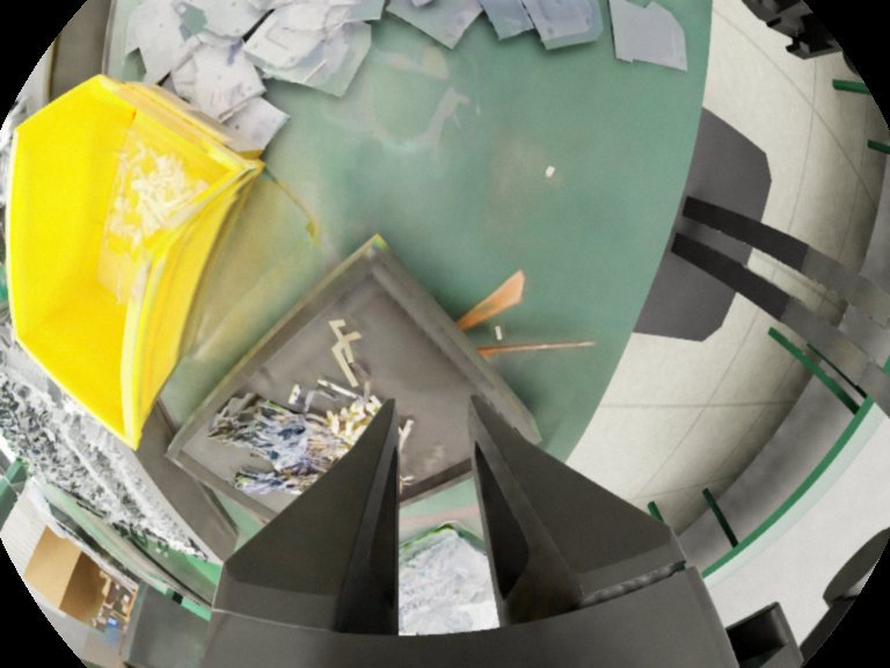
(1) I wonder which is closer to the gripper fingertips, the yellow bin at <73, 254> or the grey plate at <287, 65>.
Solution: the grey plate
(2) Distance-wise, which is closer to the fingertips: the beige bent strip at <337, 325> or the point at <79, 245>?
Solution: the beige bent strip at <337, 325>
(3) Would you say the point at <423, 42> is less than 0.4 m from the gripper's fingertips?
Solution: yes
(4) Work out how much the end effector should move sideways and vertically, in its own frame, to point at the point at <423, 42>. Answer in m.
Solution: right: 0.001 m, up: 0.130 m
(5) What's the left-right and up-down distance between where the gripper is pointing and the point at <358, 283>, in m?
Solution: left: 0.030 m, up: 0.022 m
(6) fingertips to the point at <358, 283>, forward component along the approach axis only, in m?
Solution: ~0.059 m
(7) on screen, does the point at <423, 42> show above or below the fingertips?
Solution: above
